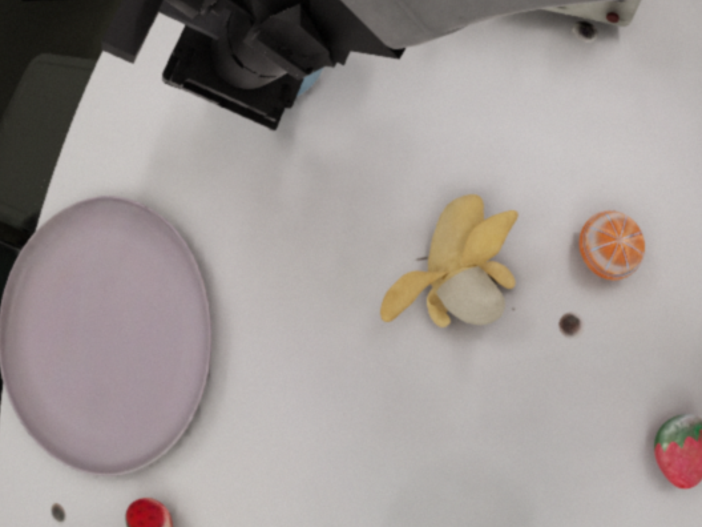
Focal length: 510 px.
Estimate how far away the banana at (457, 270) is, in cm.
41.0
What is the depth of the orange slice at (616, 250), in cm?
42.3
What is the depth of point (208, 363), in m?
0.389
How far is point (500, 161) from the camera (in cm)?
45.2
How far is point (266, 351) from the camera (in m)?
0.409
